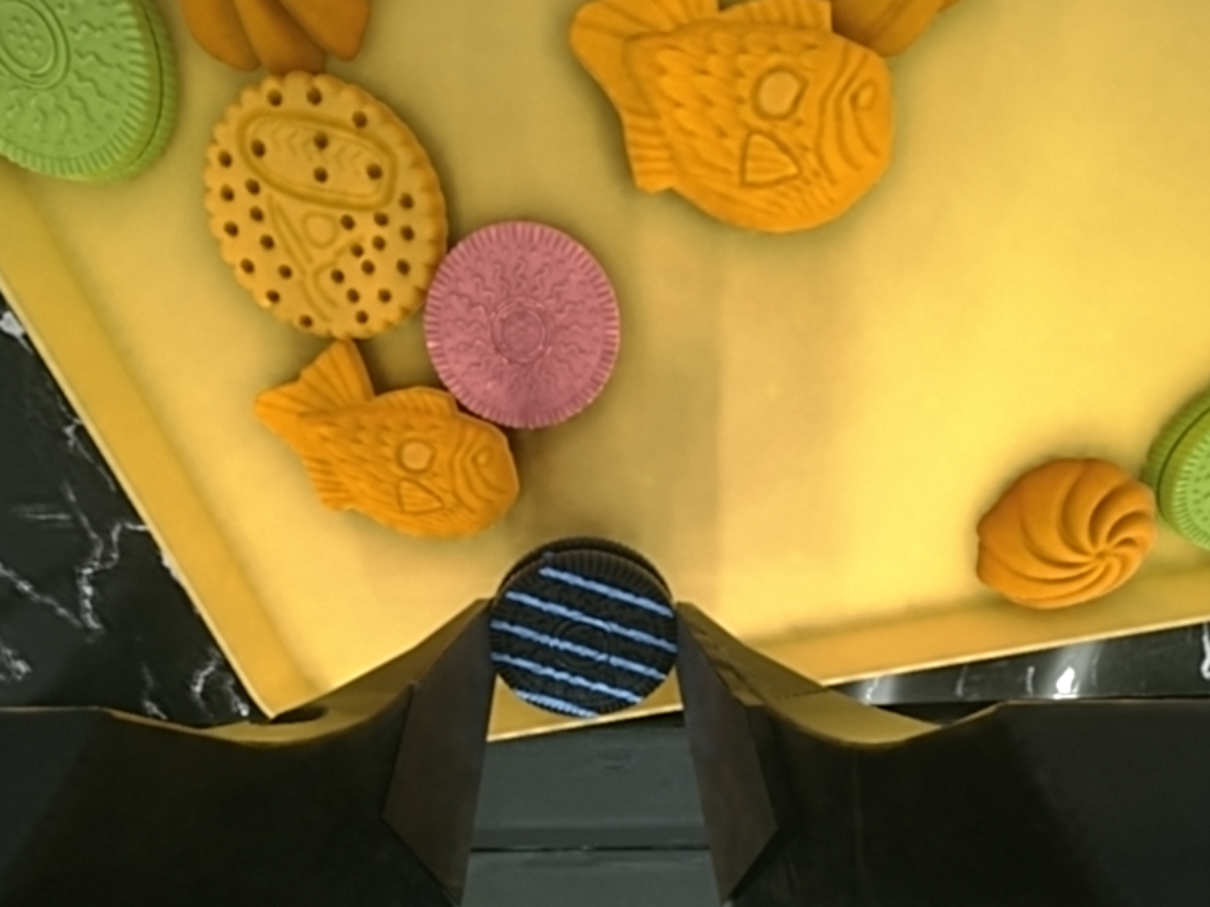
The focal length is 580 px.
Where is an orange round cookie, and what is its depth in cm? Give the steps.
Pixel: (359, 212)
Edges: (243, 286), (404, 125)
Size in the image = √((404 − 243)² + (286 − 125)²) = 228 px
Actual size ≈ 4.9 cm
Depth = focal length × actual size ÷ size in the image = 580 × 4.9 ÷ 228 = 12.5 cm
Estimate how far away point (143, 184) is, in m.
0.130
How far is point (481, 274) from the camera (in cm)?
12.8
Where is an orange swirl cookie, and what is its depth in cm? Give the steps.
Pixel: (1045, 535)
Edges: (1066, 457), (1066, 605)
Size in the image = 605 − 457 = 148 px
Actual size ≈ 4.0 cm
Depth = focal length × actual size ÷ size in the image = 580 × 4.0 ÷ 148 = 15.7 cm
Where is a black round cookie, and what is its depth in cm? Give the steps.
Pixel: (581, 599)
Edges: (489, 626), (677, 626)
Size in the image = 677 − 489 = 188 px
Actual size ≈ 4.4 cm
Depth = focal length × actual size ÷ size in the image = 580 × 4.4 ÷ 188 = 13.6 cm
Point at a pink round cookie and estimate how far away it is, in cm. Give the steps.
Pixel: (543, 320)
Edges: (521, 221), (521, 427)
Size in the image = 427 − 221 = 206 px
Actual size ≈ 4.4 cm
Depth = focal length × actual size ÷ size in the image = 580 × 4.4 ÷ 206 = 12.4 cm
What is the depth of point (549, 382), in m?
0.138
